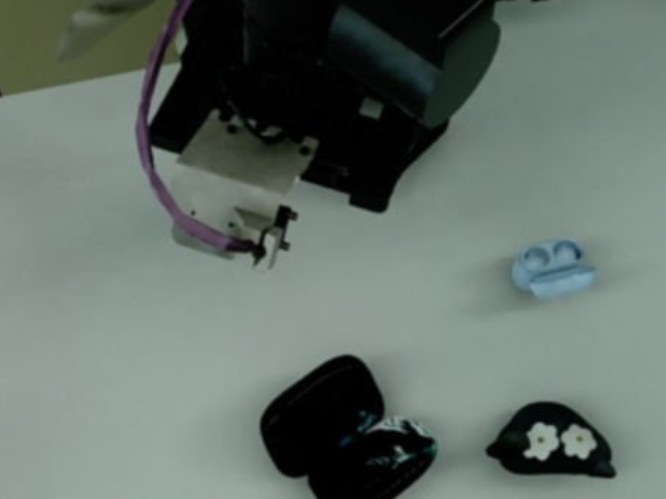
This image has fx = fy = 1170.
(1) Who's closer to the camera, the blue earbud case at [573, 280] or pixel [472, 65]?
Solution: pixel [472, 65]
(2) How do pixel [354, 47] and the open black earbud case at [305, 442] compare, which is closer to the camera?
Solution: pixel [354, 47]
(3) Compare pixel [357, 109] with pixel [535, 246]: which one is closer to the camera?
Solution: pixel [357, 109]
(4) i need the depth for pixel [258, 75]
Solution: 59.1 cm
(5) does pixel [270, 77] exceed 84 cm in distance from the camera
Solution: no
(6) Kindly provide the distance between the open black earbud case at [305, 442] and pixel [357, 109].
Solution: 21.5 cm
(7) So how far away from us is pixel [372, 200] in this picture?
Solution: 61.7 cm
